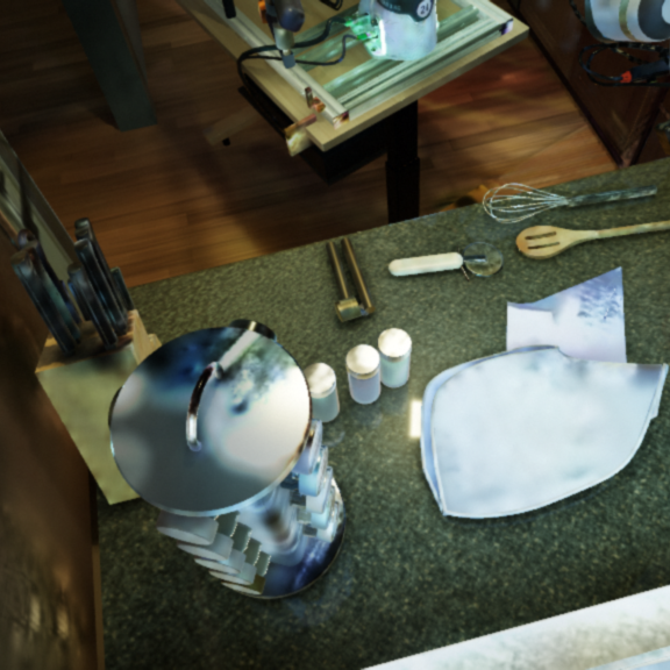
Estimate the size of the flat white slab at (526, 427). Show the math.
Actual size ≈ 29.9 cm
Opposite edges: (421, 457), (661, 390)
Size in pixels = √((661 − 421)² + (457 − 390)²) = 249 px
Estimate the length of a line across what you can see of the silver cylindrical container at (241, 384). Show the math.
Actual size ≈ 13.3 cm
Opposite edges: (185, 515), (309, 390)
Size in pixels = √((309 − 185)² + (515 − 390)²) = 176 px
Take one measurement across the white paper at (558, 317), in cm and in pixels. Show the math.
Actual size ≈ 16.3 cm
Opposite edges: (507, 320), (623, 314)
Size in pixels = √((623 − 507)² + (320 − 314)²) = 116 px
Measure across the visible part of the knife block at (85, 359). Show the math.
Actual size ≈ 12.8 cm
Opposite edges: (41, 384), (144, 328)
Size in pixels = √((144 − 41)² + (384 − 328)²) = 117 px
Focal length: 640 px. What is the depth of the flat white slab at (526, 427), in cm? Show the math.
Distance from the camera = focal length × actual size ÷ size in pixels = 640 × 29.9 ÷ 249 = 76.9 cm
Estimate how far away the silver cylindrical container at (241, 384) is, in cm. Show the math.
Distance from the camera = focal length × actual size ÷ size in pixels = 640 × 13.3 ÷ 176 = 48.4 cm
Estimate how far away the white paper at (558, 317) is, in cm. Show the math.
Distance from the camera = focal length × actual size ÷ size in pixels = 640 × 16.3 ÷ 116 = 89.9 cm
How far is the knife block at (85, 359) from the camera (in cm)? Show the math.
Distance from the camera = focal length × actual size ÷ size in pixels = 640 × 12.8 ÷ 117 = 70.0 cm
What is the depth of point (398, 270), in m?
0.96
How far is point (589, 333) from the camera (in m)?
0.90
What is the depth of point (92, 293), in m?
0.65
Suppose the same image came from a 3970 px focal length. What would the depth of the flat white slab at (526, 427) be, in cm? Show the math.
Distance from the camera = focal length × actual size ÷ size in pixels = 3970 × 29.9 ÷ 249 = 476.7 cm
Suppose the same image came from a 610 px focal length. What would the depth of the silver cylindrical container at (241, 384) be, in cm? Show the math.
Distance from the camera = focal length × actual size ÷ size in pixels = 610 × 13.3 ÷ 176 = 46.1 cm
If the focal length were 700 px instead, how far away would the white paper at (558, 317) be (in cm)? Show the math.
Distance from the camera = focal length × actual size ÷ size in pixels = 700 × 16.3 ÷ 116 = 98.4 cm
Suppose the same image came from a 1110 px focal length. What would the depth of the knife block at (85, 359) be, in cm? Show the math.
Distance from the camera = focal length × actual size ÷ size in pixels = 1110 × 12.8 ÷ 117 = 121.4 cm
